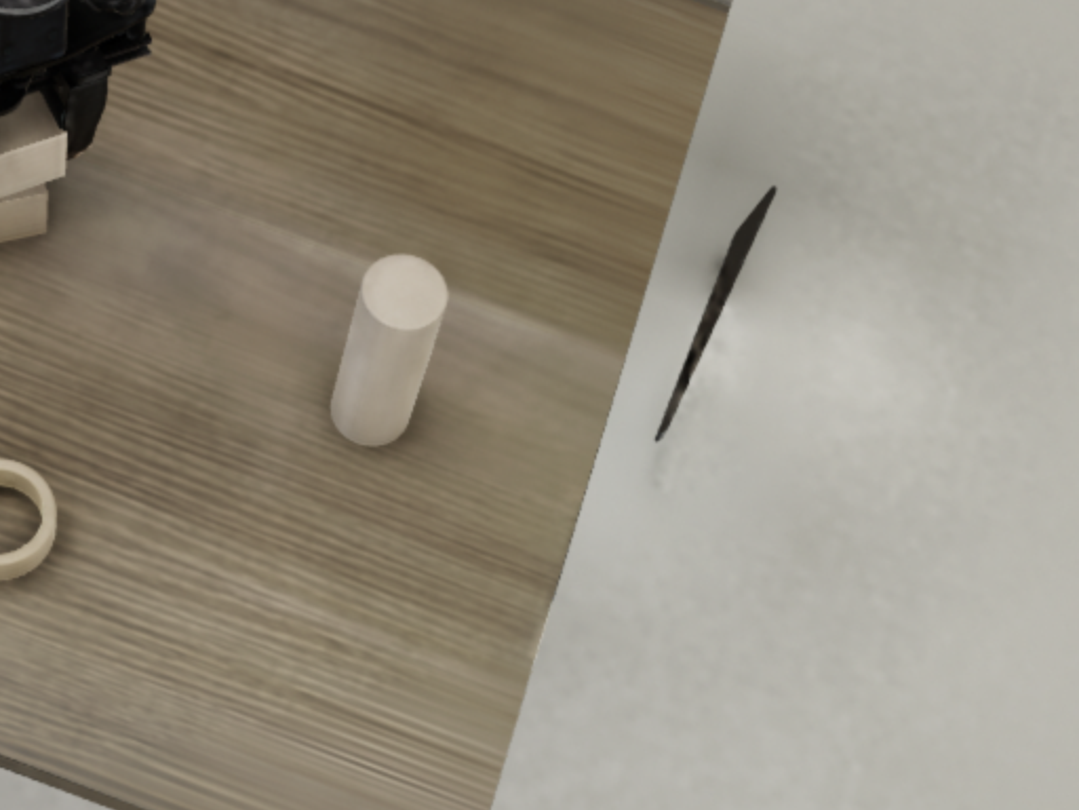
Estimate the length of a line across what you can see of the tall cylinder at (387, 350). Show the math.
Real span ≈ 2.9 cm
Endpoints: (348, 337), (427, 363)
Apparent span = √((427 − 348)² + (363 − 337)²) = 83 px
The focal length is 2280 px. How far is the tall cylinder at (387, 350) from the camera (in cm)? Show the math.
Depth = focal length × real span ÷ apparent span = 2280 × 2.9 ÷ 83 = 79.7 cm
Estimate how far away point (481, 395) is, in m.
0.848
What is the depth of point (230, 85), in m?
0.894
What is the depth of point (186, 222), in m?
0.863
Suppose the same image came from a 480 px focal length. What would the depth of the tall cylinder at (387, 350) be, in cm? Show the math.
Depth = focal length × real span ÷ apparent span = 480 × 2.9 ÷ 83 = 16.8 cm
